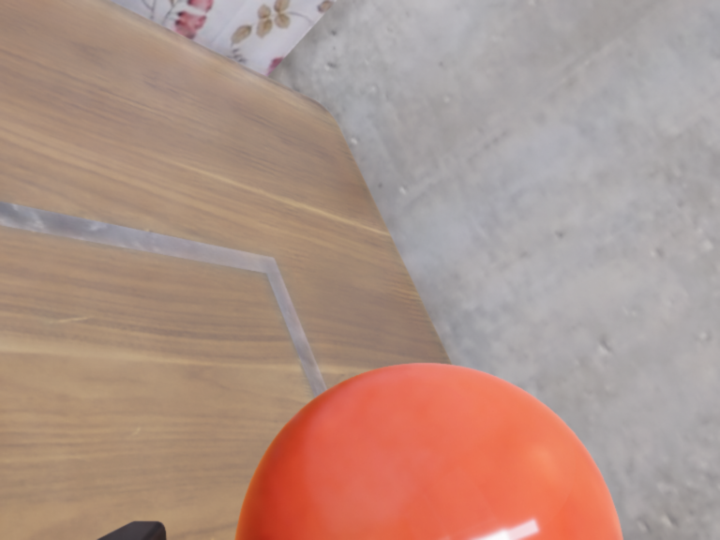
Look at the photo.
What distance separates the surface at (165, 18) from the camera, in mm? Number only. 753
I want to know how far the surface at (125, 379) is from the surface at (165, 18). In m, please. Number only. 0.426
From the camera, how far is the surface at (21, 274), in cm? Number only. 43.7
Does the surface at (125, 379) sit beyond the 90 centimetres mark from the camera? No
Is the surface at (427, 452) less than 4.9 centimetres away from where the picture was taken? No
